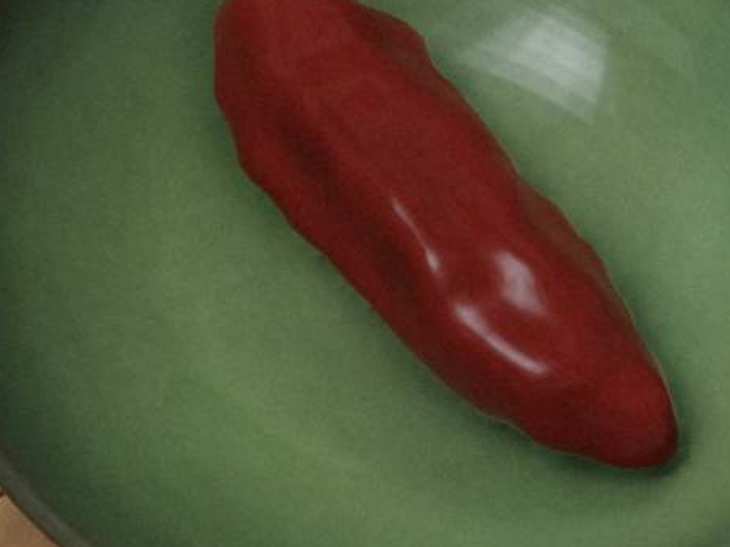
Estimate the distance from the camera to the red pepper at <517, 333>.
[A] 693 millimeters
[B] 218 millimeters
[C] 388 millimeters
C

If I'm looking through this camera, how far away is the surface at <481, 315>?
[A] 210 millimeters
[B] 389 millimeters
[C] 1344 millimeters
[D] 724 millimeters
B

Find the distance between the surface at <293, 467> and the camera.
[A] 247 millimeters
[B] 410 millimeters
B

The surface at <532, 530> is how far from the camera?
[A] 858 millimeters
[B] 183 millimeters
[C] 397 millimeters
C

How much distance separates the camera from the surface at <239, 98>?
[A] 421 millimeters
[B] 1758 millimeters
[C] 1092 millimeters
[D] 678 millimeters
A

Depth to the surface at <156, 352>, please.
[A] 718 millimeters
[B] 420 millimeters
B

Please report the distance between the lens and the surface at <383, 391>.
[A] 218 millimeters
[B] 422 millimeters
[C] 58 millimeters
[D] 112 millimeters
B

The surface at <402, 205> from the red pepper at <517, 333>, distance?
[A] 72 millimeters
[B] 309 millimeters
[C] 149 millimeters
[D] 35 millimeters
D

